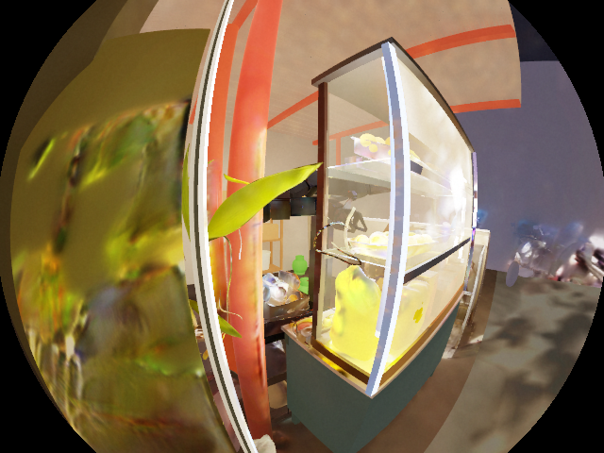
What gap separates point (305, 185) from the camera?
3.303 feet

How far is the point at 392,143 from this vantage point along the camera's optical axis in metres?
0.407

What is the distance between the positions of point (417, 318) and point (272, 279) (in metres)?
0.668

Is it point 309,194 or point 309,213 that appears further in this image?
point 309,194

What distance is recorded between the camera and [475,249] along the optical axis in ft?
5.519

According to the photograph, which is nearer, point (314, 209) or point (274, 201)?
point (274, 201)

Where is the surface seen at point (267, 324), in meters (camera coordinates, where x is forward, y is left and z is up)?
(0.807, 0.144, -0.407)

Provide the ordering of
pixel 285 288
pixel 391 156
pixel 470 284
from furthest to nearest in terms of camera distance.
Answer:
pixel 470 284 → pixel 285 288 → pixel 391 156

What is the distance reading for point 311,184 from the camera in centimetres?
101.6

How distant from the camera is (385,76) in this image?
0.395 m

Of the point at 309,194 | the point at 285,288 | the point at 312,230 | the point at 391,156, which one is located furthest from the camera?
the point at 312,230

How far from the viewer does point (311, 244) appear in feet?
4.333

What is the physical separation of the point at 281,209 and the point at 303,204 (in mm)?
93

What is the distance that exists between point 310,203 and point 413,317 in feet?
1.882

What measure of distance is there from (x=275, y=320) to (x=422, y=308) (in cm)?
60.0

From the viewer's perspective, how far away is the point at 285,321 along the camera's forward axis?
867 millimetres

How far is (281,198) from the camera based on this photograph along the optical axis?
31.64 inches

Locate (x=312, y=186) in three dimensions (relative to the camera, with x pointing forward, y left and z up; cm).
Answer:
(101.8, -5.3, 19.6)

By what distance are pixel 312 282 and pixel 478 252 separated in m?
1.804

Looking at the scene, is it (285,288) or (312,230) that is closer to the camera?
(285,288)

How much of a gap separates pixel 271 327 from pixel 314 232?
0.647 m

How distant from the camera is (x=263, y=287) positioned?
96.9 centimetres

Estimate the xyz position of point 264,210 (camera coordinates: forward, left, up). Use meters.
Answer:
(0.819, 0.147, 0.061)
